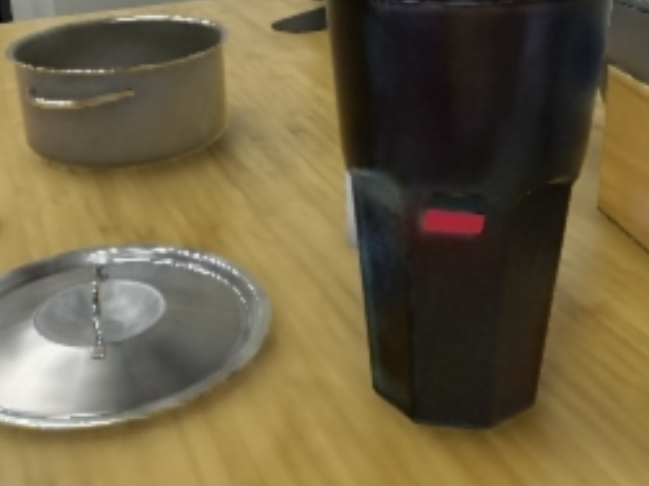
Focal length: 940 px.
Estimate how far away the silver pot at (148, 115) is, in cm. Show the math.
Real span ≈ 10.9 cm
Edges: (18, 91), (226, 91)
Span in pixels = 226 - 18 = 208 px
Distance = focal length × real span / span in pixels = 940 × 10.9 / 208 = 49.3 cm
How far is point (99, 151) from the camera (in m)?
0.478
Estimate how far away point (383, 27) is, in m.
0.230
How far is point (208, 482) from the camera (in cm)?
26.4
